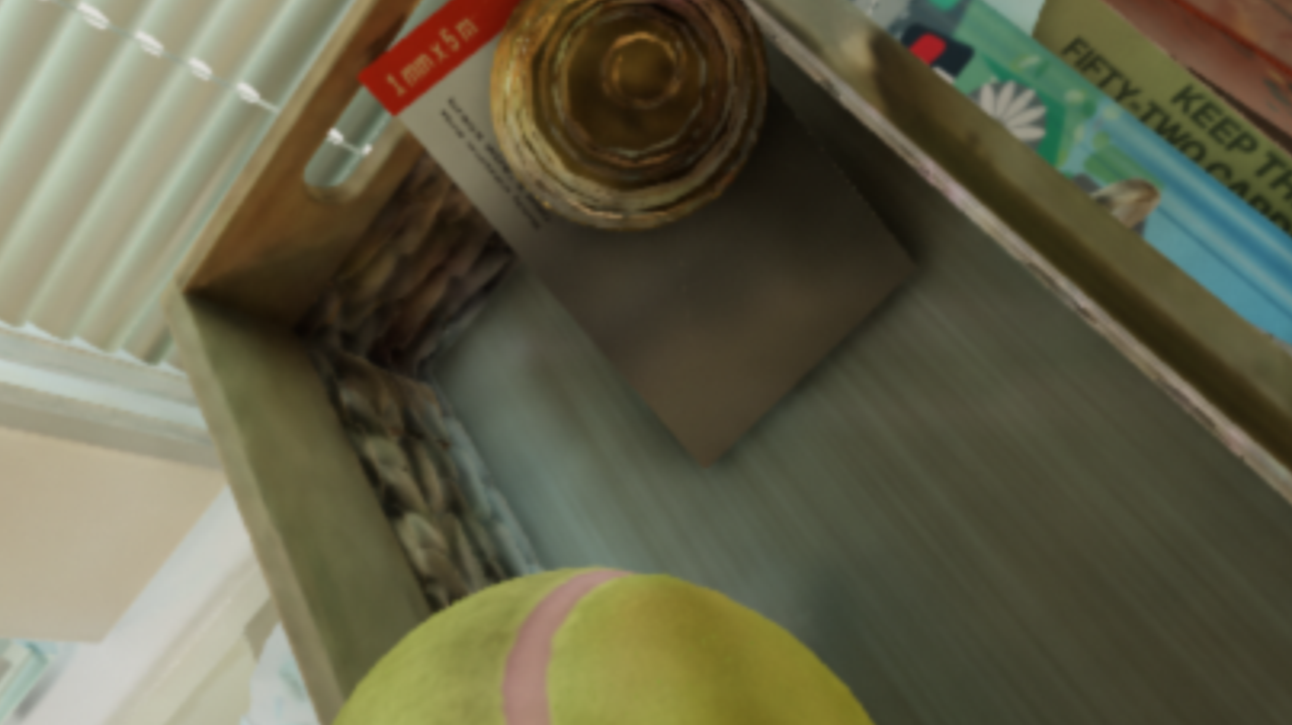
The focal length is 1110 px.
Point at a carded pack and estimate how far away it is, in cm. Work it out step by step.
Pixel: (758, 258)
Edge pixels: (532, 272), (769, 61)
Size in pixels = sqrt((769 - 532)^2 + (272 - 61)^2) = 317 px
True size ≈ 8.5 cm
Depth = focal length * true size / size in pixels = 1110 * 8.5 / 317 = 29.8 cm
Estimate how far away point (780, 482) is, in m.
0.32
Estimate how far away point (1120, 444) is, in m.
0.26
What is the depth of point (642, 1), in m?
0.28
